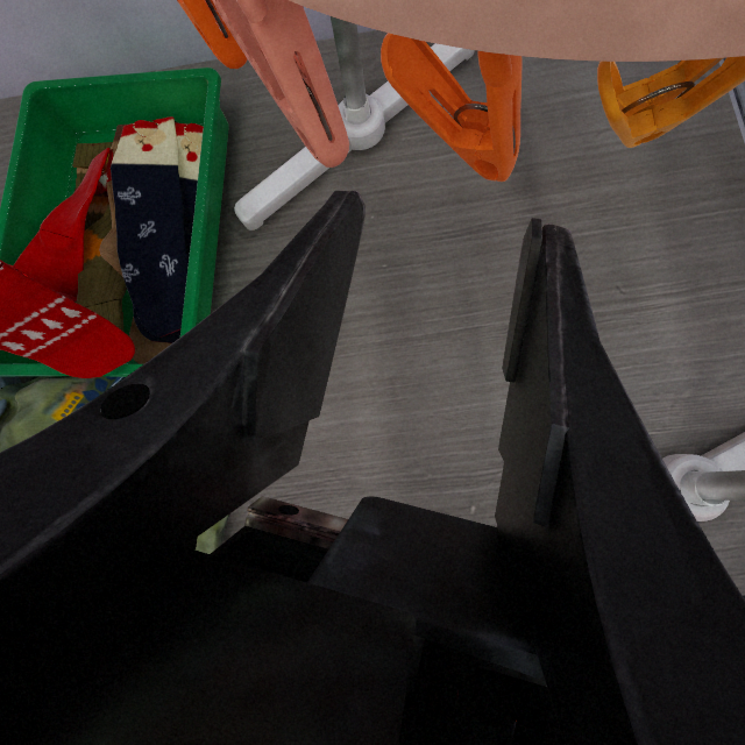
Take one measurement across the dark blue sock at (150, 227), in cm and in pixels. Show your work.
True size ≈ 7.2 cm
Endpoints: (116, 231), (183, 225)
Size in the image = √((183 − 116)² + (231 − 225)²) = 67 px
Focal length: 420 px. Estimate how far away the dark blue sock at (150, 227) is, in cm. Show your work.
Depth = focal length × true size ÷ size in the image = 420 × 7.2 ÷ 67 = 45.1 cm
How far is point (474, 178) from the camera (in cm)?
49.2
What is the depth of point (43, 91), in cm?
50.3
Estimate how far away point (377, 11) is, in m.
0.082
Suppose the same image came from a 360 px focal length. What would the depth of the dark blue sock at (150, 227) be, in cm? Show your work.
Depth = focal length × true size ÷ size in the image = 360 × 7.2 ÷ 67 = 38.7 cm
